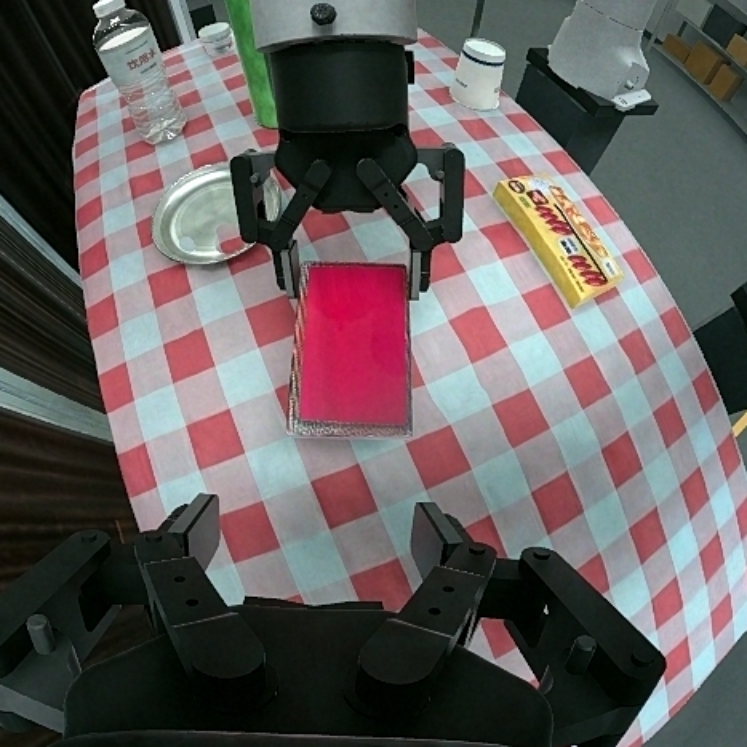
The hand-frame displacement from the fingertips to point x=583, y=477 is 23 cm right, 4 cm down and 14 cm forward.
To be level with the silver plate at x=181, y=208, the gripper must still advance 26 cm.
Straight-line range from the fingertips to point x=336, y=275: 18 cm.
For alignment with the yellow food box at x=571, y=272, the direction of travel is right.
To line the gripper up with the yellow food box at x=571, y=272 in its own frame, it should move 24 cm right and 14 cm up.
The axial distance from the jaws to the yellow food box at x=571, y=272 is 19 cm.
